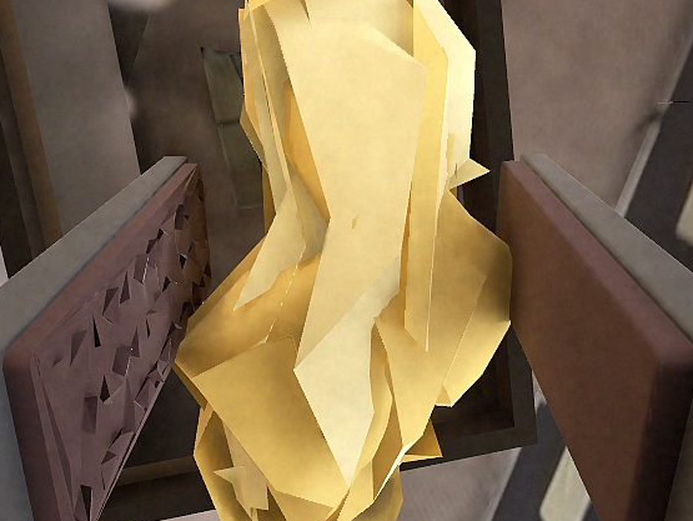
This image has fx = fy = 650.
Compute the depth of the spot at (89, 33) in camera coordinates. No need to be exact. 20 cm
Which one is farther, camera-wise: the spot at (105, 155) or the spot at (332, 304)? the spot at (105, 155)
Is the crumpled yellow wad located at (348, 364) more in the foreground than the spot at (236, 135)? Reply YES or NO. YES
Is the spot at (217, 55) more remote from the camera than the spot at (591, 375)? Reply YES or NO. YES
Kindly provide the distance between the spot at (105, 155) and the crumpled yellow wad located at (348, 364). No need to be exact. 15 cm
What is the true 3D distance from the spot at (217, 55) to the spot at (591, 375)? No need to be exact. 23 cm
